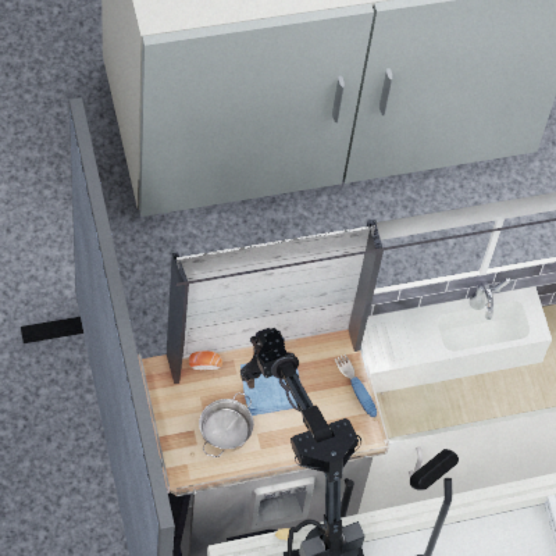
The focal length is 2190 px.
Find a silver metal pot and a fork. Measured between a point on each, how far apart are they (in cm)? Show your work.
Silver metal pot: pixel (232, 430), depth ≈ 395.8 cm
Fork: pixel (370, 403), depth ≈ 400.3 cm
Gap in the image plane ≈ 25.2 cm
Depth gap = 400.3 - 395.8 = 4.5 cm
Distance = √(gap in the image plane² + depth gap²) = √(25.2² + 4.5²) = 25.6 cm
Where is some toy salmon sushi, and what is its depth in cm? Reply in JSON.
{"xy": [196, 363], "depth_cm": 398.3}
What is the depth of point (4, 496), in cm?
440.1
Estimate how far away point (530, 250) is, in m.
4.820
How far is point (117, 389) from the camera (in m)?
3.941
